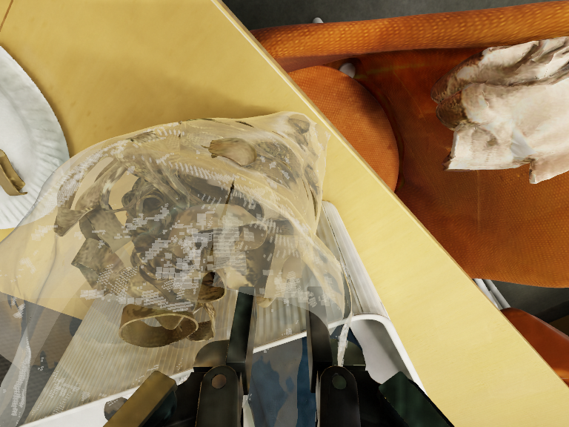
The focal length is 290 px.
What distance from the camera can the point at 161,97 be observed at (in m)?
0.257

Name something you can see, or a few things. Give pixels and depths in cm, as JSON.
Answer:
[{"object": "light pink cloth", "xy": [504, 112], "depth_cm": 29.7}]

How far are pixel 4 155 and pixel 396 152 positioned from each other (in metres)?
0.662

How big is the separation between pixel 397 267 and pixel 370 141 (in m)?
0.319

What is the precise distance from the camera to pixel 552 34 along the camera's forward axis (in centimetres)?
26.4

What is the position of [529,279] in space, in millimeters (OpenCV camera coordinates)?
(432, 116, 520)

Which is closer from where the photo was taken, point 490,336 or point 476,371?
point 490,336

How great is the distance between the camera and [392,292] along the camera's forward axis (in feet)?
1.529

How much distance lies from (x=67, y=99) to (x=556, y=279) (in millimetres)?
710

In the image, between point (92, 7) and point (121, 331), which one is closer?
point (121, 331)

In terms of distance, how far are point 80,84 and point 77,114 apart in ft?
0.091

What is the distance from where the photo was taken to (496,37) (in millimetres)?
281

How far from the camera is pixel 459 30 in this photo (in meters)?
0.294

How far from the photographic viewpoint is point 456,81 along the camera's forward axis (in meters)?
0.331

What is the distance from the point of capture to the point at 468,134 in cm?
35.4

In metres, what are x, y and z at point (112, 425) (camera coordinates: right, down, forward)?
(-0.049, 0.060, 0.083)

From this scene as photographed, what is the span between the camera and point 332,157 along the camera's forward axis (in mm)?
308

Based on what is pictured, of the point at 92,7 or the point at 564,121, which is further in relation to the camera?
the point at 564,121
